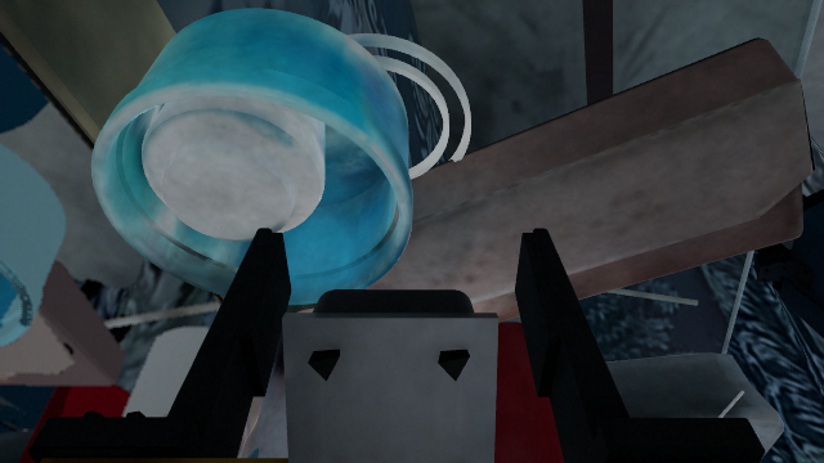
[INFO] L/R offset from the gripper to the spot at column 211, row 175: left by 5.5 cm
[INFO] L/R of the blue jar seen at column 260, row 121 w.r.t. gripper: left
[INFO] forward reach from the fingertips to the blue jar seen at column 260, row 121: 1.9 cm
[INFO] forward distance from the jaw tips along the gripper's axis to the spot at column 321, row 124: 4.4 cm
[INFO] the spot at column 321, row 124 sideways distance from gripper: left by 2.7 cm
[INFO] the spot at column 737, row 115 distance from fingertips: 11.1 cm
